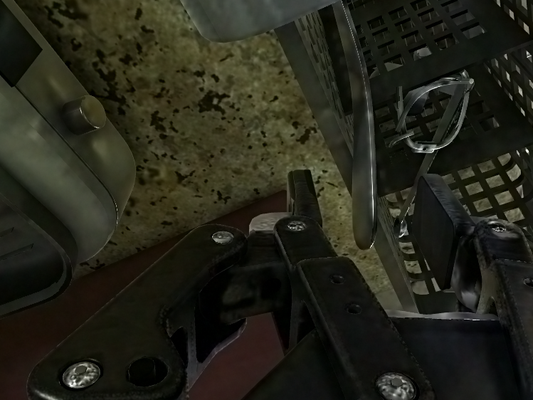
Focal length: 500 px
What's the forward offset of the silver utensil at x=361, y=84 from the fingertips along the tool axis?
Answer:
about 2.2 cm
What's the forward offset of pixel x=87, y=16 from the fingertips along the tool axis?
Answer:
about 15.1 cm
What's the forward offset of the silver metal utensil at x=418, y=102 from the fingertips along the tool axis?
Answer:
about 7.8 cm
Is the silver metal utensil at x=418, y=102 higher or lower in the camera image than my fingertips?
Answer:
higher
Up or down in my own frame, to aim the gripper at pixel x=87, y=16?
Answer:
up
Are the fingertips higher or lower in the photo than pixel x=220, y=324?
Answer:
higher
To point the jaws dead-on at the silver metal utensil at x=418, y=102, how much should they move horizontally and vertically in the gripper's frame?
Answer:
3.9 cm to the right, 1.1 cm up
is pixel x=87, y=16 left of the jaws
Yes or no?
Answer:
yes
